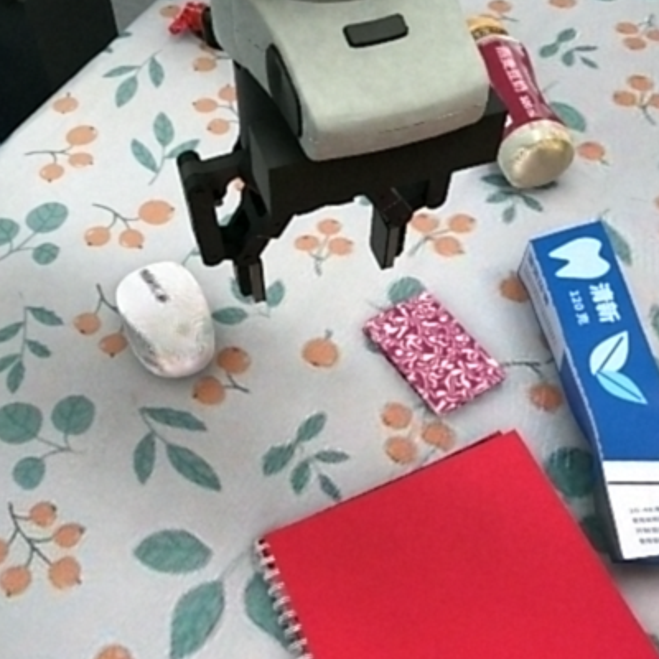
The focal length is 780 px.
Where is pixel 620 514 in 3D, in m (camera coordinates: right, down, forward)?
(0.158, 0.101, 0.448)

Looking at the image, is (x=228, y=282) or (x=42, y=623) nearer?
(x=42, y=623)

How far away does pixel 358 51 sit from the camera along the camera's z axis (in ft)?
0.84

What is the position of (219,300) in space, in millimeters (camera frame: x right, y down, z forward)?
(-82, -22, 574)

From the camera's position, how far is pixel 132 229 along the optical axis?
2.011 feet

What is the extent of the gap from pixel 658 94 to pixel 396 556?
0.49 m

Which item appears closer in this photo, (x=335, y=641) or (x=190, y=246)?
(x=335, y=641)

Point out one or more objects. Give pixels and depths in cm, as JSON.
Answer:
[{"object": "white computer mouse", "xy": [168, 336], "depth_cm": 52.2}, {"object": "playing card", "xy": [432, 343], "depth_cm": 54.7}]

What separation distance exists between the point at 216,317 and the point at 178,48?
13.13 inches

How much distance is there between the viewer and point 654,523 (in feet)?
1.46

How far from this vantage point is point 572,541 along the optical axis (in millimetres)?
453

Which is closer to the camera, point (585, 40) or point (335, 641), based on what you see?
point (335, 641)

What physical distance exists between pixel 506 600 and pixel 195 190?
276 mm

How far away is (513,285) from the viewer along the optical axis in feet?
1.93

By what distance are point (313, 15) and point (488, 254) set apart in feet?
1.21

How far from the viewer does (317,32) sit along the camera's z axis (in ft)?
0.84

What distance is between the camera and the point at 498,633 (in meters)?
0.43

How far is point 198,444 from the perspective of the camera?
19.90 inches
